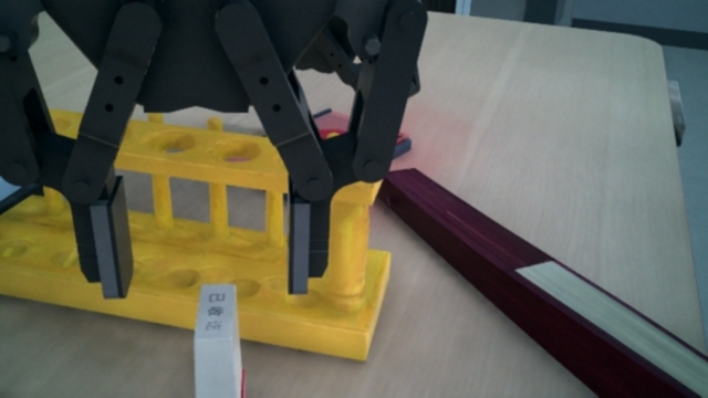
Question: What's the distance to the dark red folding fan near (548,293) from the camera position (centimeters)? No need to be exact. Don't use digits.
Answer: Thirty-seven centimetres.

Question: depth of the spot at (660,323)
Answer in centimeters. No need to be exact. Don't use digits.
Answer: Thirty-nine centimetres.

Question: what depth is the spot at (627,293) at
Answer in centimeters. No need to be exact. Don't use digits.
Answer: Forty-two centimetres.

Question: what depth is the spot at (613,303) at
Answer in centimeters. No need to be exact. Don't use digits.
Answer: Thirty-seven centimetres.

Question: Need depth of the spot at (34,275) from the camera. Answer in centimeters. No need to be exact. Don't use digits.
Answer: Thirty-eight centimetres.

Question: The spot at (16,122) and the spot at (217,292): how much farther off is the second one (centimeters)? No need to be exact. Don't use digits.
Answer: Six centimetres.

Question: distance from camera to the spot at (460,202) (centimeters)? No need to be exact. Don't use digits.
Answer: Forty-six centimetres.

